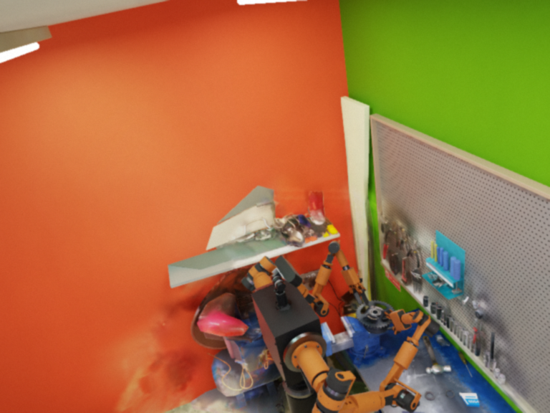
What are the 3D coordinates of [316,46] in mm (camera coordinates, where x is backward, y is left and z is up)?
(-2201, -224, 851)

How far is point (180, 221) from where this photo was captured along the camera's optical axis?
239.0 centimetres

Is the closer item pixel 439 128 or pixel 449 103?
pixel 449 103

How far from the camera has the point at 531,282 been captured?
1.381 meters

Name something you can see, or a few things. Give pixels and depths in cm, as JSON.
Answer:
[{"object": "hammer", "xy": [437, 370], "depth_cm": 192.7}, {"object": "blue bench vise", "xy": [355, 330], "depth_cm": 203.2}, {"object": "teal tool rack", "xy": [440, 238], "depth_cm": 183.6}]

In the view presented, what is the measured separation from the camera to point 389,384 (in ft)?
5.188

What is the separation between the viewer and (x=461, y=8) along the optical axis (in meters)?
1.341

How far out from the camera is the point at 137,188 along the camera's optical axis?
2.237 metres

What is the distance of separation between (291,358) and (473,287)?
82.8 cm

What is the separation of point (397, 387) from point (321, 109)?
4.881 feet

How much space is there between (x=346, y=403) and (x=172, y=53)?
171.0 centimetres

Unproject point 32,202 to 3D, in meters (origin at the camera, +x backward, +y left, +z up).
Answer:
(-2.110, 1.241, 0.020)

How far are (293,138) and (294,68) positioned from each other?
0.383 m

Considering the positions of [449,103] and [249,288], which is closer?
[449,103]

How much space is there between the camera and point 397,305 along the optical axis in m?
2.596

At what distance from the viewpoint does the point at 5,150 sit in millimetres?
1977

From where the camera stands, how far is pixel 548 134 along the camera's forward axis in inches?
46.05

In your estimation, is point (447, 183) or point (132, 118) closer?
point (447, 183)
